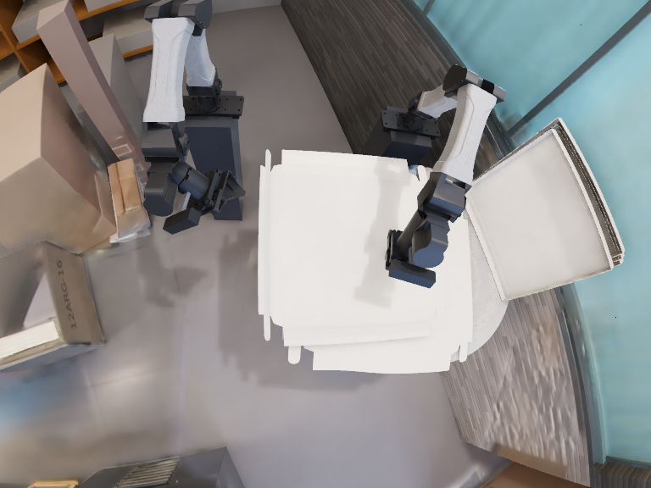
The Euclidean distance from the white tray @ column 510, row 208 to the brown cardboard box @ column 120, row 179 measures 1449 millimetres.
The depth at the spot at column 34, row 369 is 1102 millimetres.
From the viewpoint of this photo, the white tray @ column 510, row 208 is 776 millimetres away.
The distance of the spot at column 504, row 280 from the spot at column 34, row 369 is about 2158 millimetres.
The vector from the spot at column 165, row 311 to the spot at column 508, row 353 has a length of 1475 millimetres.
